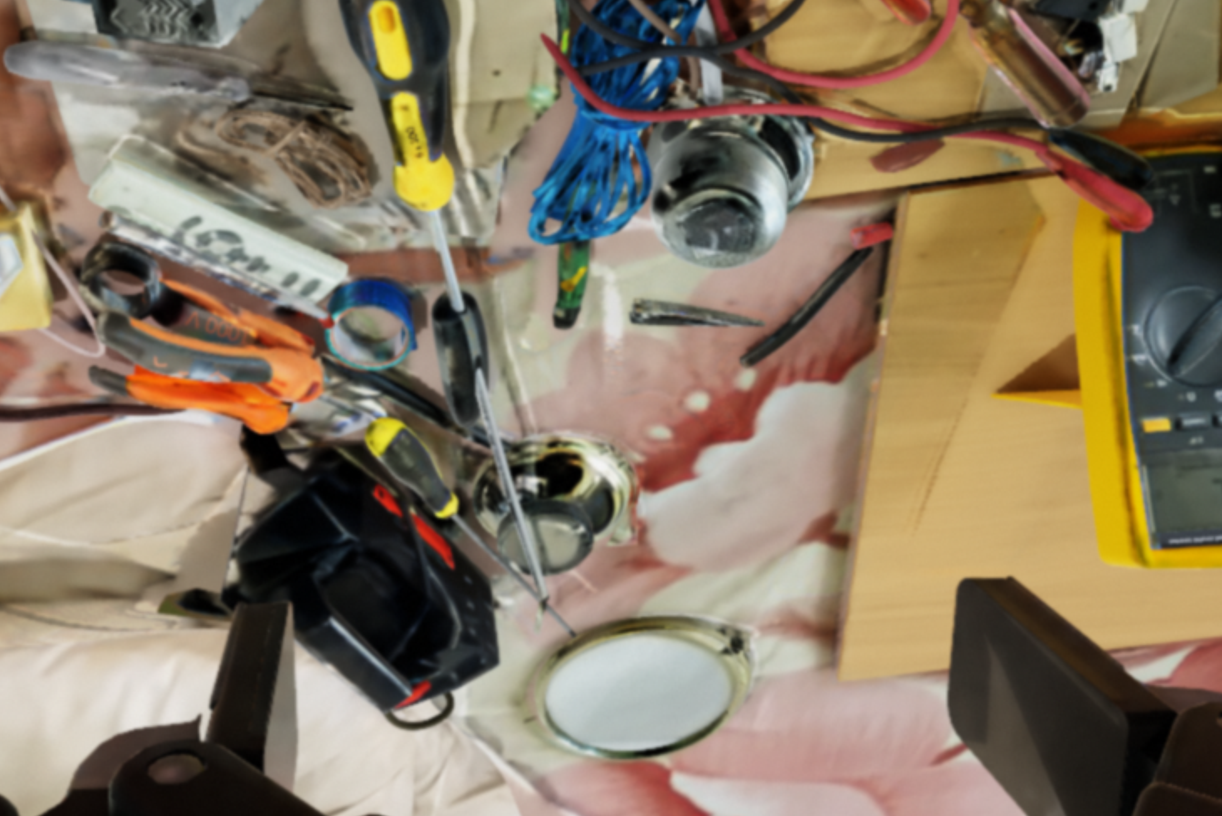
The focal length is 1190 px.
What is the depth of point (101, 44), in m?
0.52
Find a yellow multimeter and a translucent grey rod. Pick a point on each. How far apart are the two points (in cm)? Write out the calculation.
Yellow multimeter: pixel (1150, 213), depth ≈ 54.9 cm
Translucent grey rod: pixel (91, 64), depth ≈ 51.1 cm
Offset in the image plane ≈ 48.2 cm
Depth offset = 54.9 - 51.1 = 3.8 cm
Total distance = sqrt(offset in the image plane^2 + depth offset^2) = sqrt(48.2^2 + 3.8^2) = 48.3 cm
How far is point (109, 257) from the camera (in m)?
0.58
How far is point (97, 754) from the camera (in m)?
0.12
